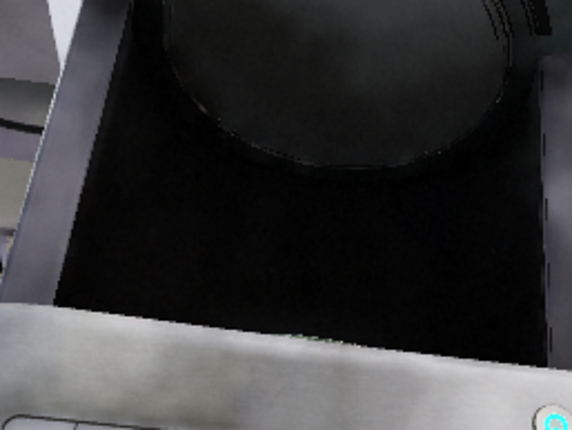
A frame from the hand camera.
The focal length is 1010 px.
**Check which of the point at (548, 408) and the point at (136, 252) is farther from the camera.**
the point at (136, 252)

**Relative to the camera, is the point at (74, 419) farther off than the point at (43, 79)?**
no

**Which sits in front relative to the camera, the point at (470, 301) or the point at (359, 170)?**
the point at (470, 301)

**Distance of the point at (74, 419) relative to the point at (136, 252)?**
about 7.1 inches

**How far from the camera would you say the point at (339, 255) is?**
about 18.9 inches

